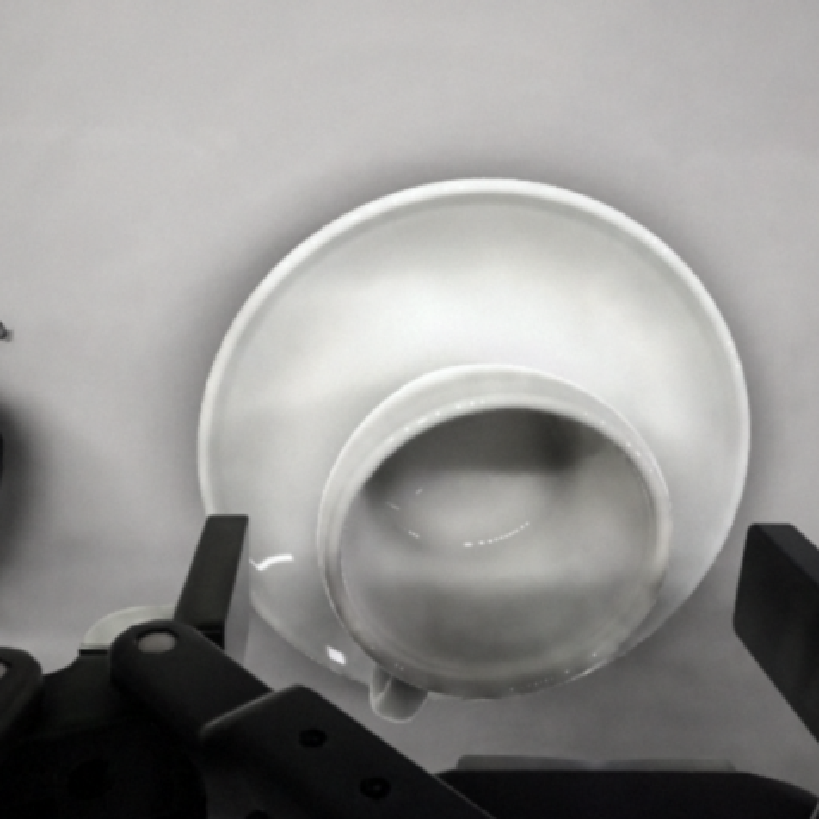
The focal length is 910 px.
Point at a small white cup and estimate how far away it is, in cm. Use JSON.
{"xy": [510, 506], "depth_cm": 20.9}
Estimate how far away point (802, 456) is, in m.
0.221
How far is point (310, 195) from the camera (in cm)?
19.8
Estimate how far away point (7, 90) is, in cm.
18.9
